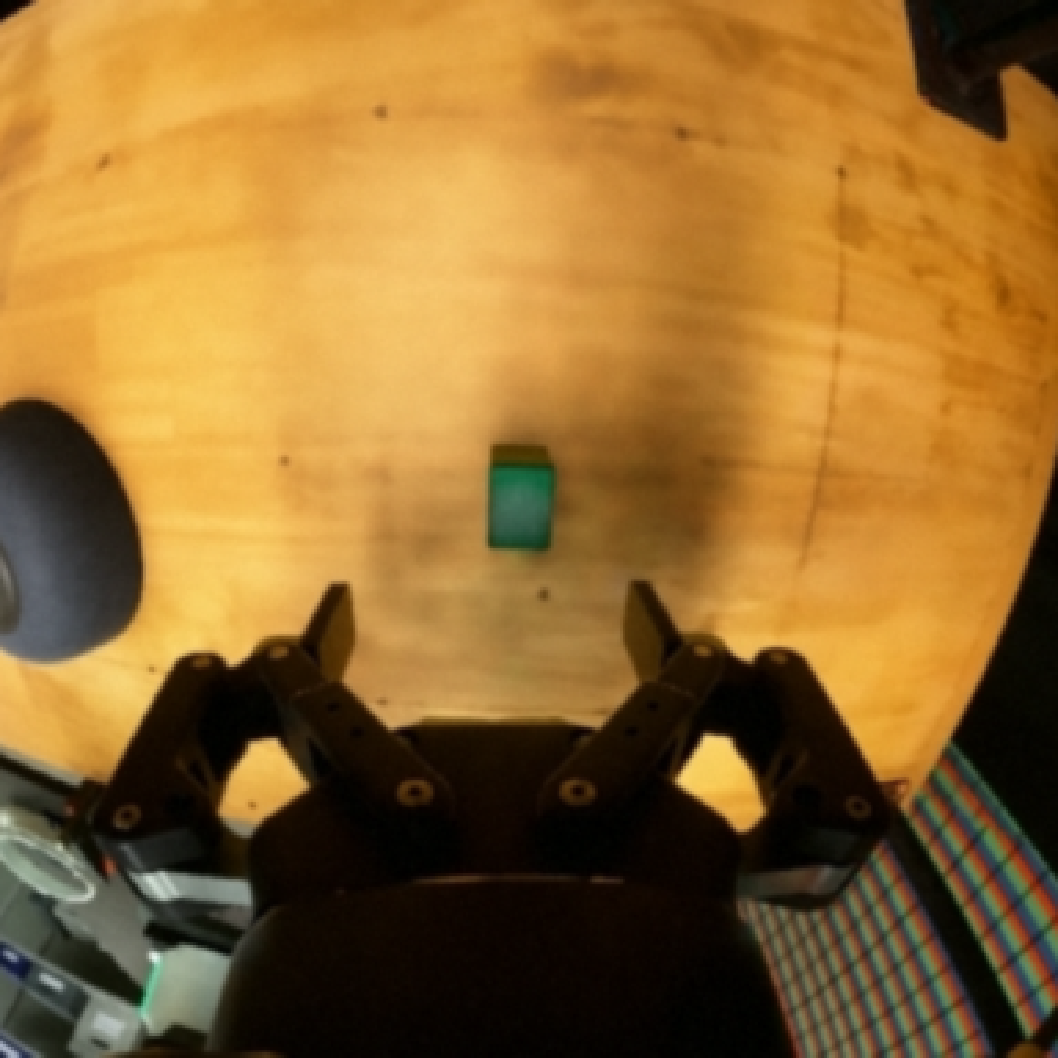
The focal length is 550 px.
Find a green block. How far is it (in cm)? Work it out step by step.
Position in the image: (522, 522)
Edge pixels: (487, 497), (553, 497)
Apparent span = 553 - 487 = 66 px
True span: about 2.6 cm
Depth = focal length * true span / apparent span = 550 * 2.6 / 66 = 21.7 cm
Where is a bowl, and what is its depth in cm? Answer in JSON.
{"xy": [39, 489], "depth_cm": 21.1}
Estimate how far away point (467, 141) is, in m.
0.20
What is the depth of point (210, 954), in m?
0.36
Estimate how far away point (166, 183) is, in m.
0.20
